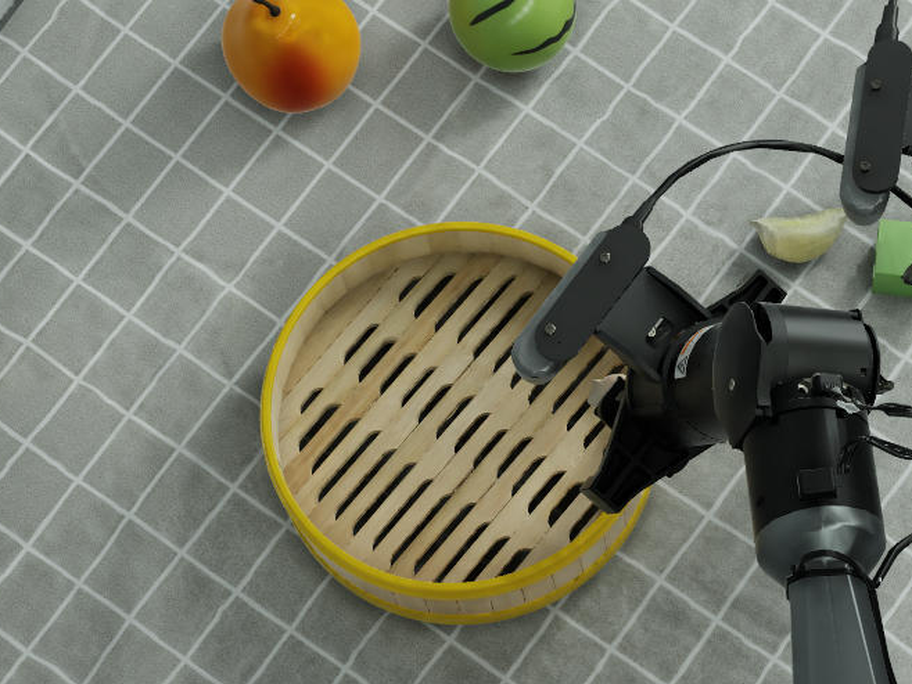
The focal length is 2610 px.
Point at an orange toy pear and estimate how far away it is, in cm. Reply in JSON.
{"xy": [307, 76], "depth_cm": 150.2}
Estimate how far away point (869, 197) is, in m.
1.307
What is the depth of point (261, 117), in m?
1.553
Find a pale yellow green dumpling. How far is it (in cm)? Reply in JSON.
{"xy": [811, 229], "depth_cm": 150.6}
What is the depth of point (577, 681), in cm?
146.0
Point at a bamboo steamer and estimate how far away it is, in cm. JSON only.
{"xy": [316, 355], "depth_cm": 148.5}
